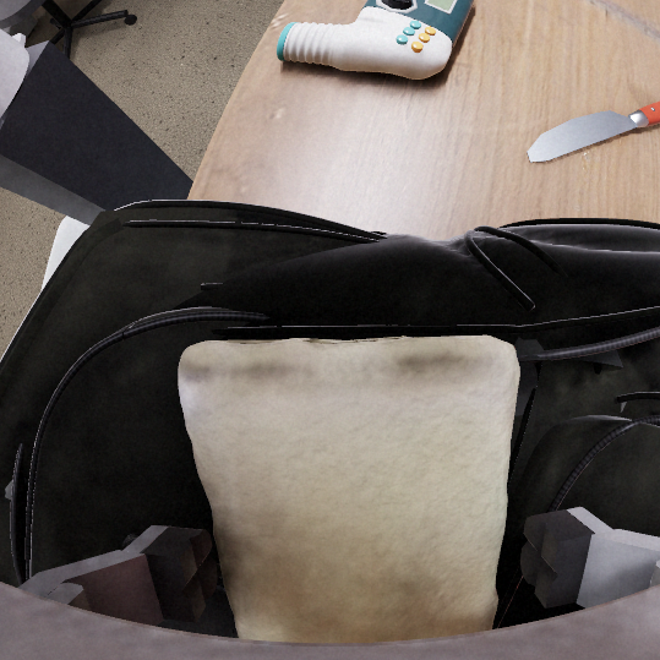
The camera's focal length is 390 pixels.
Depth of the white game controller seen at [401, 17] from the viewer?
0.192 m
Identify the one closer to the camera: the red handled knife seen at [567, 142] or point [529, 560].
point [529, 560]
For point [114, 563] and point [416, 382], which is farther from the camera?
point [416, 382]
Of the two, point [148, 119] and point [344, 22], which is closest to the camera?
point [344, 22]
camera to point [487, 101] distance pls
0.226 m
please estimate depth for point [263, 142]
0.234 m
